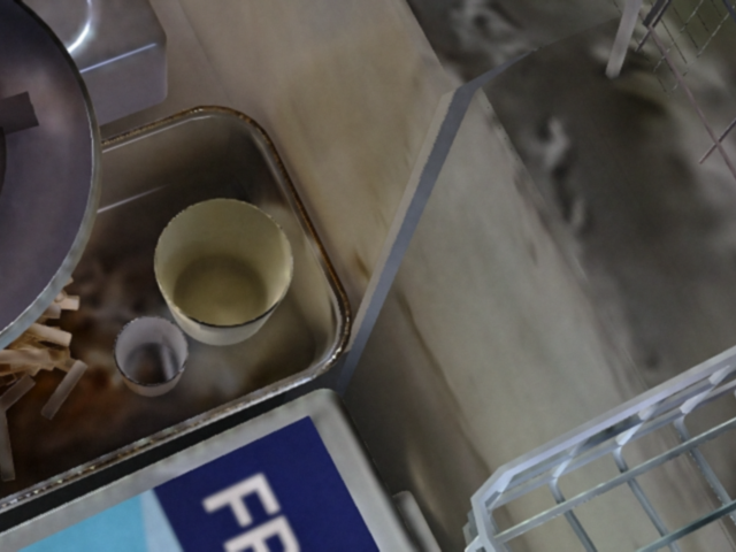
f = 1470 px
A string stretched from the pale yellow container at column 212, row 247 to the spot at pixel column 182, row 397 would measure 3.7 in.
The real-world distance between the fries at column 35, row 358 and the small cup at column 145, row 343 is approximately 2.9 in.
The pale yellow container at column 212, row 247 appears at a camera distance of 36.1 in.
The camera sees the fries at column 35, row 358 at a depth of 33.8 in.
